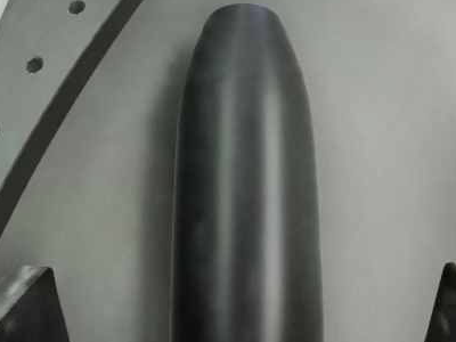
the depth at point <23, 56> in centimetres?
That's 11.2 centimeters.
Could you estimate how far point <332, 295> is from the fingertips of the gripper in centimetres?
About 6.2 centimeters straight-line.
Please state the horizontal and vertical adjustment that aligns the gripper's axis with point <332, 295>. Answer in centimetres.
To line the gripper up with point <332, 295> in its own frame, it should move 3.0 centimeters to the right and 2.9 centimeters down.
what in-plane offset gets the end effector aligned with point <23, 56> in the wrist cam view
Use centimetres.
7.0 centimeters to the left and 4.8 centimeters up, roughly.
